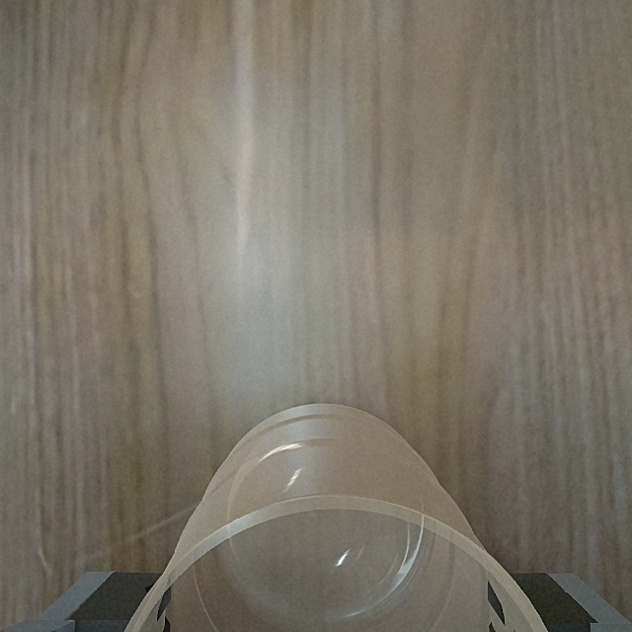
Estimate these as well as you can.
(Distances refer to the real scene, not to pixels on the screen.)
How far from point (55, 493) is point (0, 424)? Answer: Best guess: 1.2 inches.
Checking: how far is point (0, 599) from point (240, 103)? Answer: I get 7.7 inches.
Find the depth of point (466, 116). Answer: The depth is 6.0 inches.
